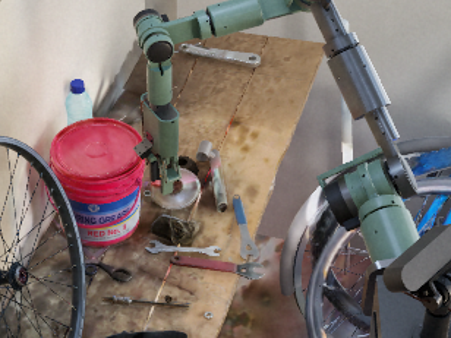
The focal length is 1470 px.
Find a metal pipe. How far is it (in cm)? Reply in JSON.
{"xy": [220, 190], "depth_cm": 316.4}
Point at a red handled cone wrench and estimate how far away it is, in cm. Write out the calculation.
Pixel: (196, 261)
Edges: (171, 263), (253, 270)
Apparent size = √((253 - 171)² + (270 - 263)²) = 82 px
Real size ≈ 16.8 cm
Depth = focal length × real size / apparent size = 1470 × 16.8 / 82 = 301.2 cm
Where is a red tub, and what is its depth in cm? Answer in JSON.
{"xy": [90, 139], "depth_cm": 305.0}
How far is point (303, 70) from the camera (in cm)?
351.0
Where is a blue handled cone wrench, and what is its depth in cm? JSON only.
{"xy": [249, 242], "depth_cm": 307.2}
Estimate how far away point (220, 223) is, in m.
3.124
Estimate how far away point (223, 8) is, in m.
2.742
